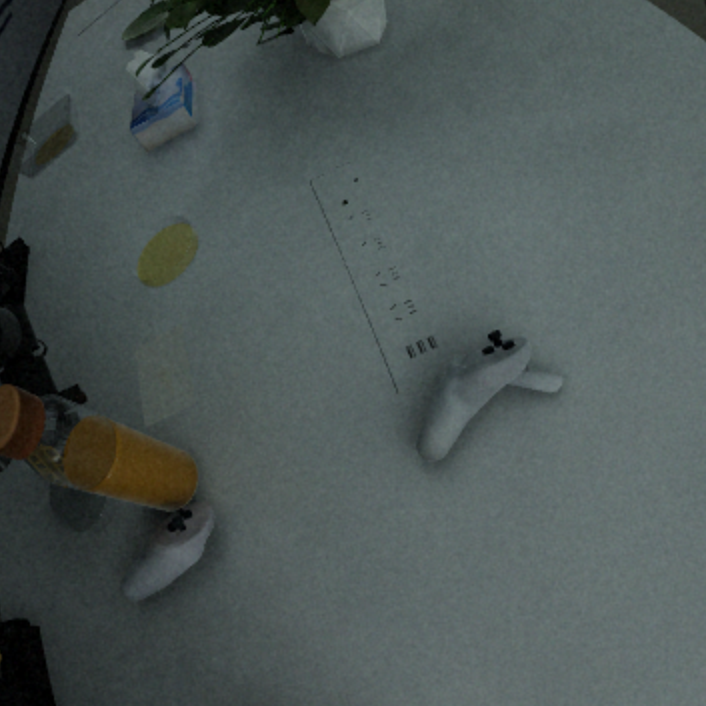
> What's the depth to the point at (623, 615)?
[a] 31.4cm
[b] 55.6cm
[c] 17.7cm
[a]
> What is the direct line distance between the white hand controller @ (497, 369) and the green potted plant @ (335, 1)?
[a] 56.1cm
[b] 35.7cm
[a]
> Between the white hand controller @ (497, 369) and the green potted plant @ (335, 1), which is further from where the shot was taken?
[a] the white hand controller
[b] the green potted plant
[b]
